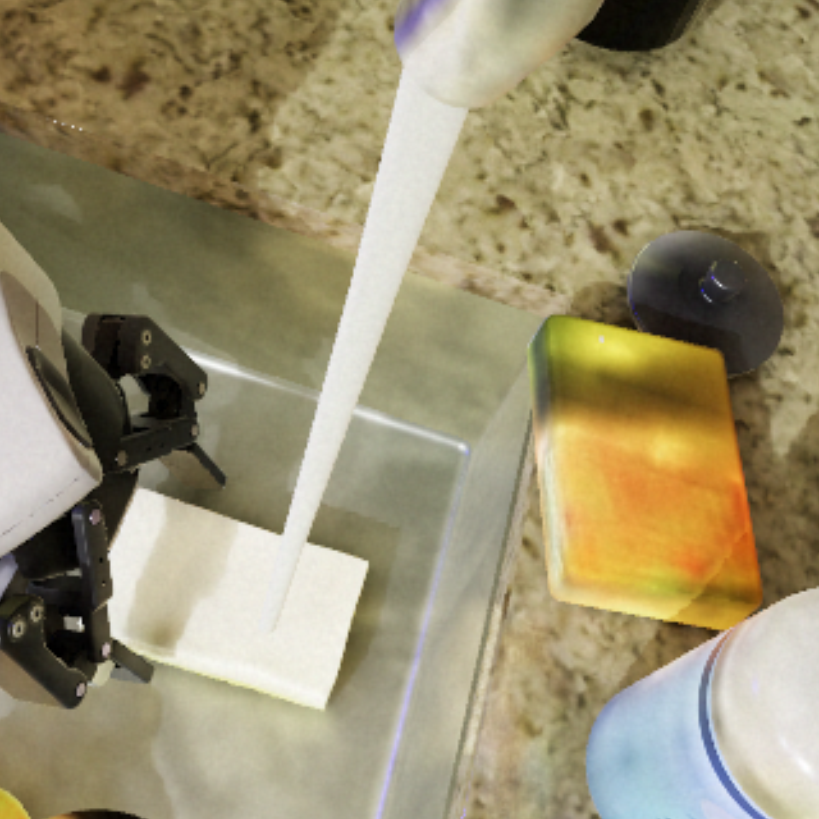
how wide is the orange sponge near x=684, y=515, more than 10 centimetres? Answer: no
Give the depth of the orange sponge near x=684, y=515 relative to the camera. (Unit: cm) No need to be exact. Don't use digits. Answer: thirty-eight centimetres
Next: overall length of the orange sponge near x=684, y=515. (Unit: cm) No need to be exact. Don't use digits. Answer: eleven centimetres
